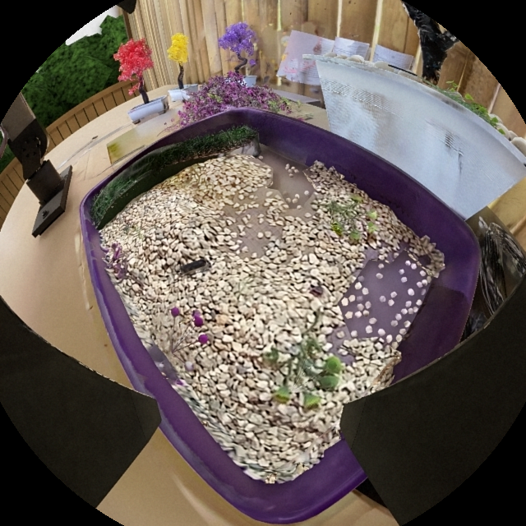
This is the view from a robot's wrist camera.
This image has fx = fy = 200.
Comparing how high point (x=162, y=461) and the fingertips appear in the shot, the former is lower.
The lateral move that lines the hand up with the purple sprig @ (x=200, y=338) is 2.8 centimetres left.
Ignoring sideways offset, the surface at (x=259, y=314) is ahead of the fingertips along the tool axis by 4.8 centimetres.
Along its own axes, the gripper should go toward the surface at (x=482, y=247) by 25.3 centimetres right and 7.1 centimetres up.
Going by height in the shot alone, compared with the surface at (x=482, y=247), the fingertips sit lower.
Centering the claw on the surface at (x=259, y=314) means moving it 0.4 centimetres right and 2.4 centimetres up.
